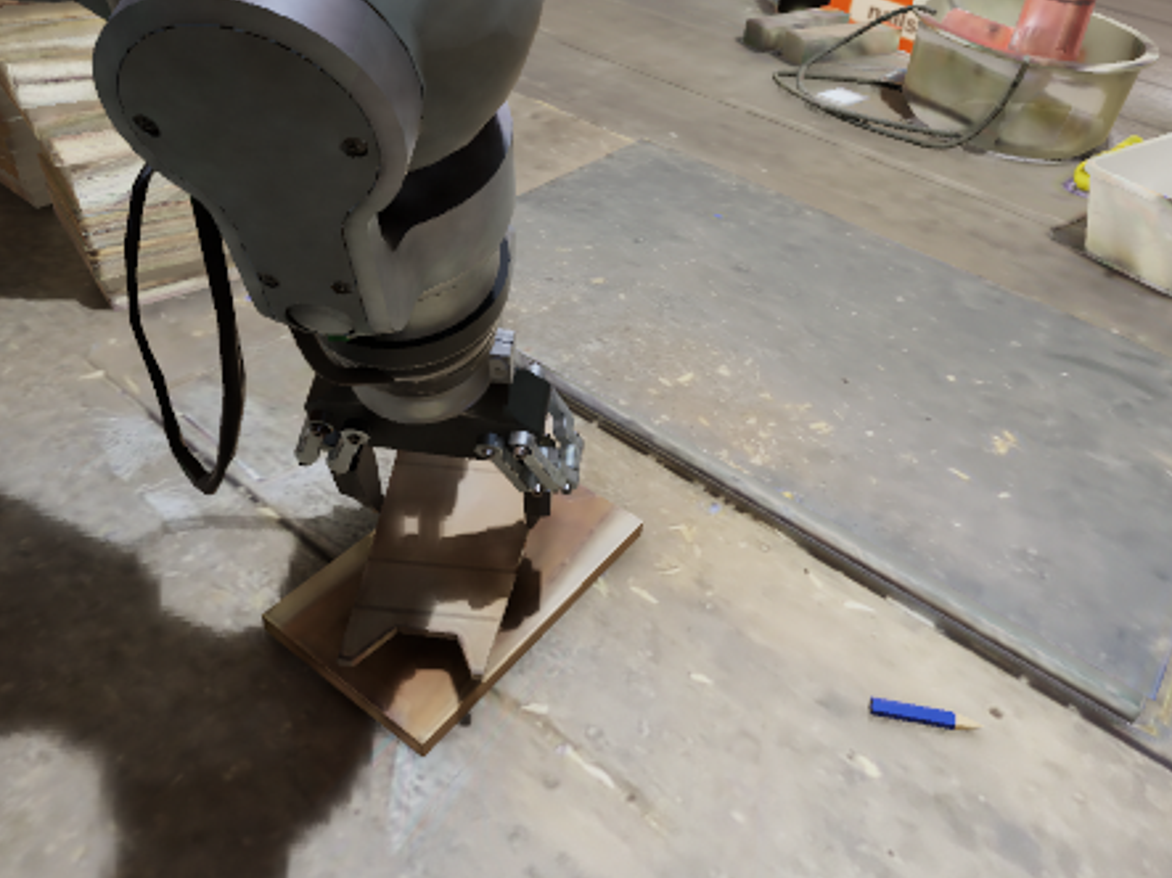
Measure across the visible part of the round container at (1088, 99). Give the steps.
Physical span ≈ 22.4 cm
Edge pixels: (912, 49), (1123, 102)
Span in the image = √((1123 - 912)² + (102 - 49)²) = 218 px
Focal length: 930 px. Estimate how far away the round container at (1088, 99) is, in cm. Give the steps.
Distance from the camera = focal length × physical span / span in the image = 930 × 22.4 / 218 = 95.6 cm
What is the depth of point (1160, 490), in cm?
56.4
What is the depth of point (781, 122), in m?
1.006
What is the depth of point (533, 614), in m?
0.444
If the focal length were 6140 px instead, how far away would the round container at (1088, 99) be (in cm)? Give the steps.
Distance from the camera = focal length × physical span / span in the image = 6140 × 22.4 / 218 = 630.9 cm
